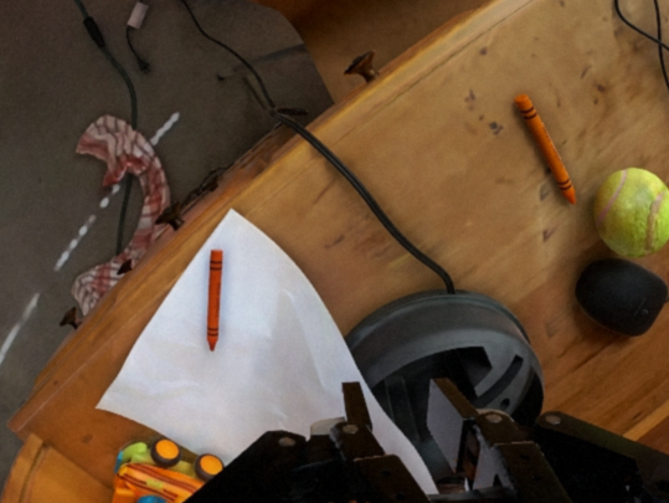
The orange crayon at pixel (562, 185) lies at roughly 268 mm from the camera.
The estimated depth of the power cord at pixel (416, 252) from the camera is 274 mm.
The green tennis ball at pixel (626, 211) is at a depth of 233 mm.
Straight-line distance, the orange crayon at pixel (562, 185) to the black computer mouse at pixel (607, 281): 84 mm.
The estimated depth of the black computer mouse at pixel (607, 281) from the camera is 282 mm.
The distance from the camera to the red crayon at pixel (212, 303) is 283 mm.
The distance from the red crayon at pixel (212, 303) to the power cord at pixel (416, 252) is 140 mm.
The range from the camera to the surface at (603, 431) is 101 mm.
